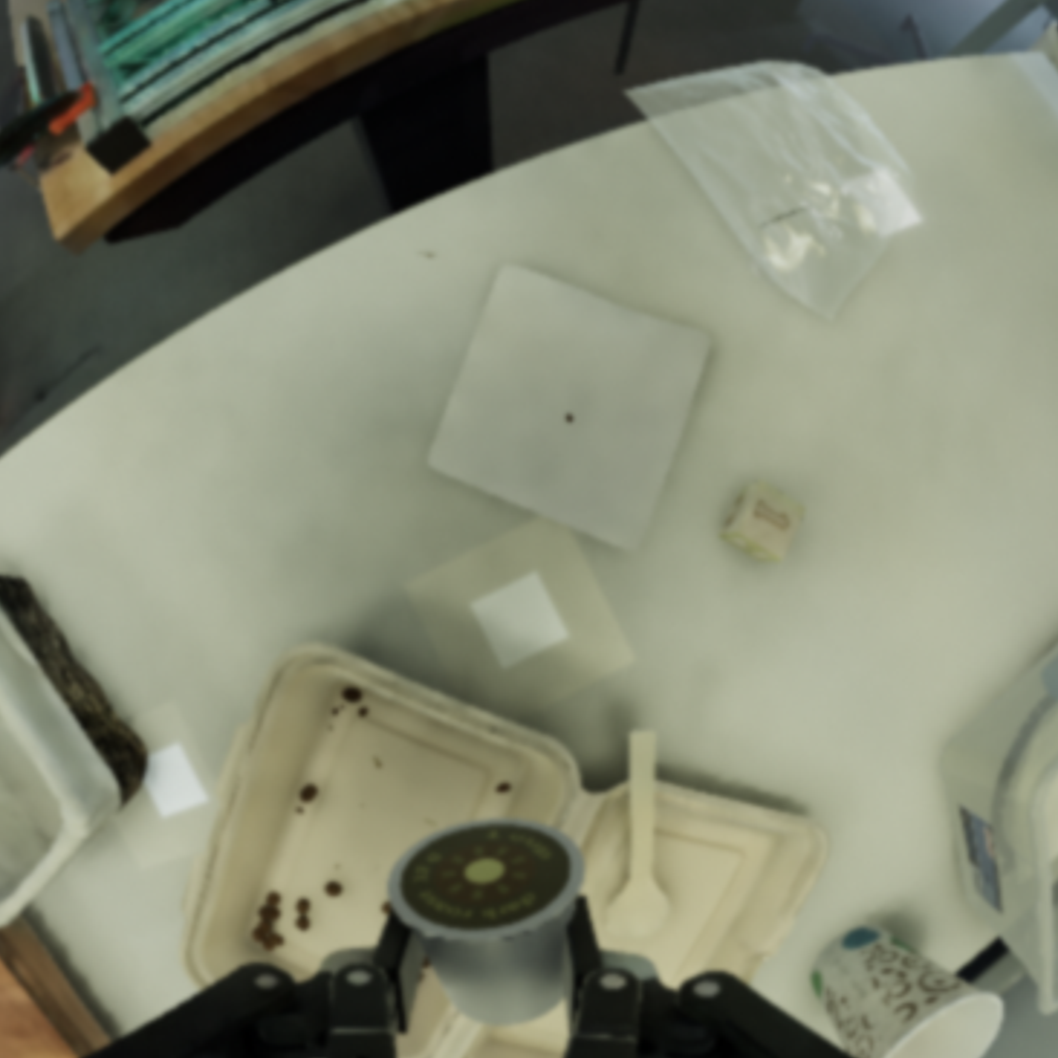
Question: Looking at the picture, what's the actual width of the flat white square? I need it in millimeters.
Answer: About 121mm, judging by the image.

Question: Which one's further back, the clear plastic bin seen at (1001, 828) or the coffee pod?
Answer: I think the clear plastic bin.

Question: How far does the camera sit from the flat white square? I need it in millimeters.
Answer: It's 316mm away.

